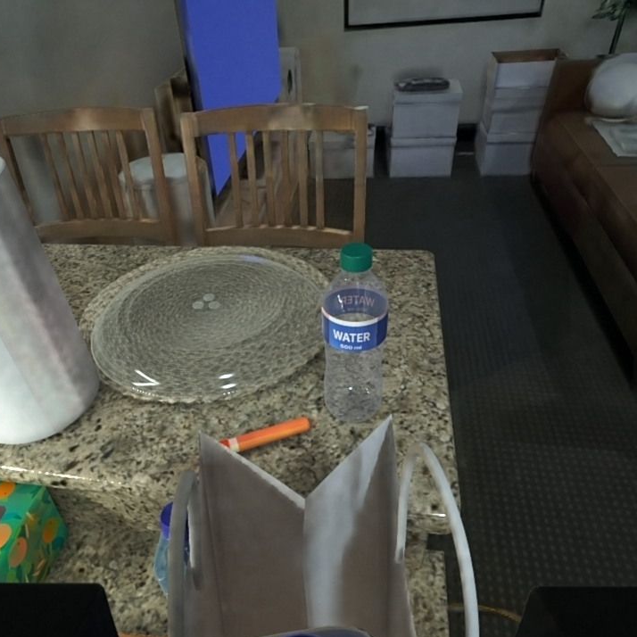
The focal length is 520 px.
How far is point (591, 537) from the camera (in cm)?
145.6
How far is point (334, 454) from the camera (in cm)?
54.6
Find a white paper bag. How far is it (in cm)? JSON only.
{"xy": [285, 549], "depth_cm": 30.9}
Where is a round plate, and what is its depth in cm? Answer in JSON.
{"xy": [244, 343], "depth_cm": 65.0}
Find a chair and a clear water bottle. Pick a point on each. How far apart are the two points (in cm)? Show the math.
Chair: at (96, 114), depth ≈ 139.3 cm
Clear water bottle: at (342, 325), depth ≈ 48.9 cm
Offset in the image plane ≈ 80.0 cm
Depth offset = 139.3 - 48.9 = 90.4 cm
Total distance = sqrt(offset in the image plane^2 + depth offset^2) = sqrt(80.0^2 + 90.4^2) = 120.7 cm
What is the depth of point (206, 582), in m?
0.319
